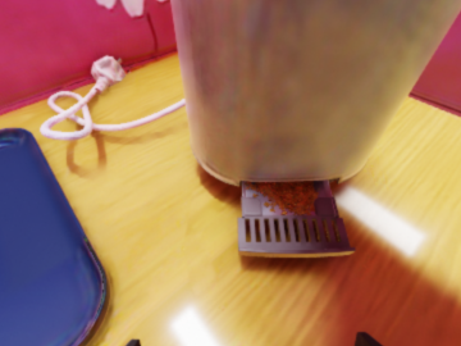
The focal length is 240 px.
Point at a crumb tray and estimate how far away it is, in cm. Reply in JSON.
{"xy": [273, 249], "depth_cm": 14.4}
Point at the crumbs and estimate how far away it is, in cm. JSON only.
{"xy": [301, 187], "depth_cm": 16.9}
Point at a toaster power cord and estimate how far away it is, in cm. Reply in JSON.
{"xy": [100, 127], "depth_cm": 22.7}
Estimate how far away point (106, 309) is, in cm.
13.8
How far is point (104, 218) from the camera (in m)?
0.18
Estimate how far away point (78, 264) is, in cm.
15.7
